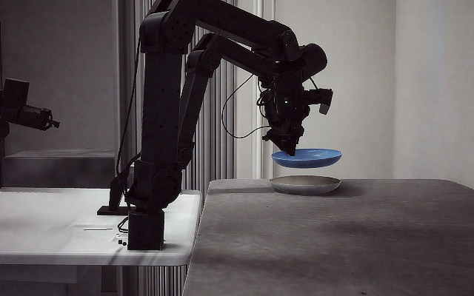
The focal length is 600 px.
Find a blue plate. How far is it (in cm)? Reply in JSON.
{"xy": [295, 161], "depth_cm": 158.2}
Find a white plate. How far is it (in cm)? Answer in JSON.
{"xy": [315, 181], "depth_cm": 176.3}
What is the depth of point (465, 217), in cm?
131.3
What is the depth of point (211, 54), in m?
1.627
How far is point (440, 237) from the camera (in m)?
1.137
